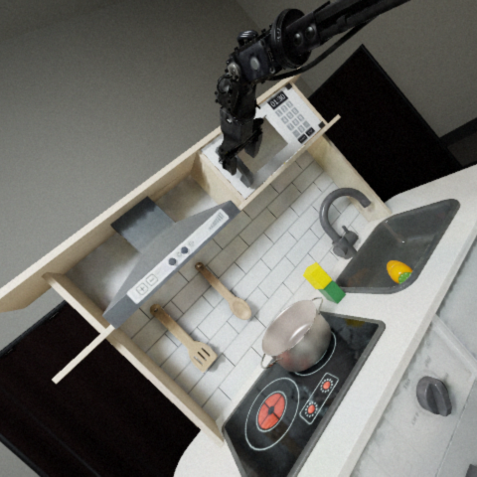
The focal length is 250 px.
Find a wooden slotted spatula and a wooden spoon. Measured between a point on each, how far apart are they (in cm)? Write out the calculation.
Wooden slotted spatula: at (193, 347), depth ~ 47.0 cm
Wooden spoon: at (244, 309), depth ~ 51.2 cm
Gap in the image plane ~ 11.5 cm
Depth gap = 51.2 - 47.0 = 4.2 cm
Distance = sqrt(gap in the image plane**2 + depth gap**2) = sqrt(11.5**2 + 4.2**2) = 12.2 cm
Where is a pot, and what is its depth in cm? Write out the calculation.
Position in the image: (287, 331)
Opposite edges: (295, 302), (295, 371)
Span in the image = 371 - 302 = 69 px
Actual span ~ 12.4 cm
Distance = focal length * actual span / span in the image = 250 * 12.4 / 69 = 44.9 cm
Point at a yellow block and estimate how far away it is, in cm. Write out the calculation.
Position in the image: (319, 282)
Opposite edges: (308, 266), (325, 286)
Span in the image = sqrt((325 - 308)**2 + (286 - 266)**2) = 26 px
Actual span ~ 5.0 cm
Distance = focal length * actual span / span in the image = 250 * 5.0 / 26 = 48.1 cm
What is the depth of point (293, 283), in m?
0.578
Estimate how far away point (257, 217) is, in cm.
58.1
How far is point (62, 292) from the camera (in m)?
0.381
